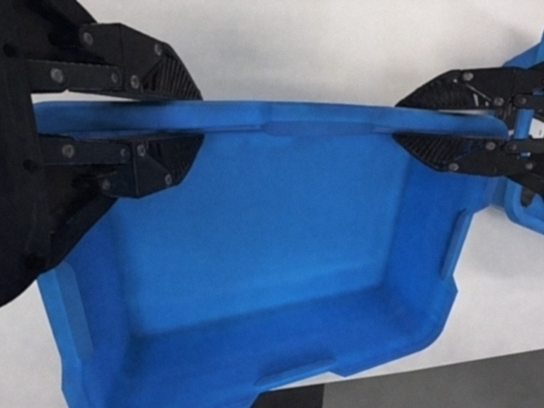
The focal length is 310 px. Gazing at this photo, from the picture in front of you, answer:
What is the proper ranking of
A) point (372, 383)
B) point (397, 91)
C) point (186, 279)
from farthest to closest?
point (372, 383) → point (397, 91) → point (186, 279)

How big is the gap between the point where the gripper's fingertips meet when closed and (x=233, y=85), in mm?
127

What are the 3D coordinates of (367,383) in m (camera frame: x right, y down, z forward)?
(0.417, 0.780, 1.329)

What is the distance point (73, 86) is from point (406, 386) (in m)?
1.714

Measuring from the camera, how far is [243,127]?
0.200m

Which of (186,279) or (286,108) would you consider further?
(186,279)

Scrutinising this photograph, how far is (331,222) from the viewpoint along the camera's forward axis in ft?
1.000

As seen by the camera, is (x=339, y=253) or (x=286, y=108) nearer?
(x=286, y=108)

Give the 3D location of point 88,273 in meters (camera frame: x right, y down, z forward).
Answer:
(-0.115, 0.044, 0.205)

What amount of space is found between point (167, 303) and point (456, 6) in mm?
478

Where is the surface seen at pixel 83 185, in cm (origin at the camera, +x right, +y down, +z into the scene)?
(-6.6, -0.7, 11.5)

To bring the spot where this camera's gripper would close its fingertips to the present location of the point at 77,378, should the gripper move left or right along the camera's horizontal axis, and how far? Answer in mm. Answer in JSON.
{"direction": "left", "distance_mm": 64}

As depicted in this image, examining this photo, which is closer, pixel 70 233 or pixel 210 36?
pixel 70 233

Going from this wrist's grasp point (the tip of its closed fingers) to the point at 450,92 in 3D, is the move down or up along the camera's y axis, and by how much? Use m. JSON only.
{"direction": "up", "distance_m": 0.022}

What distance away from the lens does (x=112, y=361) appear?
0.242 meters

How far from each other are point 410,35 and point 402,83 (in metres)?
0.057

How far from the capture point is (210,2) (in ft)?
0.951

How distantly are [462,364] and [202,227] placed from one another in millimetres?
1793

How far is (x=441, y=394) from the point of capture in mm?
1480

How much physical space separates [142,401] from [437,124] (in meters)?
0.297

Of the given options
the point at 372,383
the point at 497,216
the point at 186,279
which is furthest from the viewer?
the point at 372,383

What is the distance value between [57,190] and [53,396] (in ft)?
0.853

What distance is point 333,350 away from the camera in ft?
0.971

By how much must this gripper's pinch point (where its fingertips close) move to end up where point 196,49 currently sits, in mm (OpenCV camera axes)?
(-15, -89, 97)

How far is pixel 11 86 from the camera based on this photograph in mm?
68

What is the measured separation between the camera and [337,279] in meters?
0.339

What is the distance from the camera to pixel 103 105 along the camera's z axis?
0.145m
